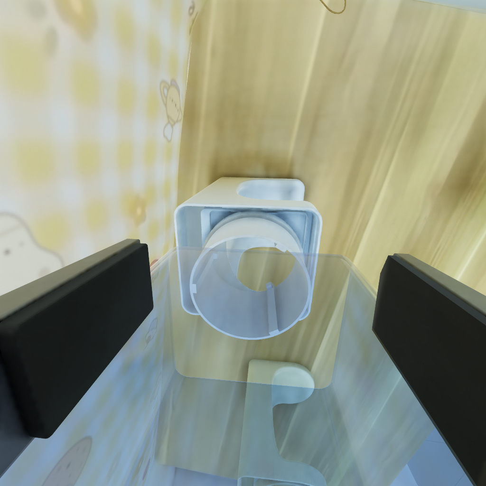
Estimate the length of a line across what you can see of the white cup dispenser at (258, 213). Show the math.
Physical size ≈ 11.5 cm
Endpoints: (175, 209), (321, 216)
Size in pixels = √((321 − 175)² + (216 − 209)²) = 146 px
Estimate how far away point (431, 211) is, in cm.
35.6
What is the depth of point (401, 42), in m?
0.290
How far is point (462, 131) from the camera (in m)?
0.317
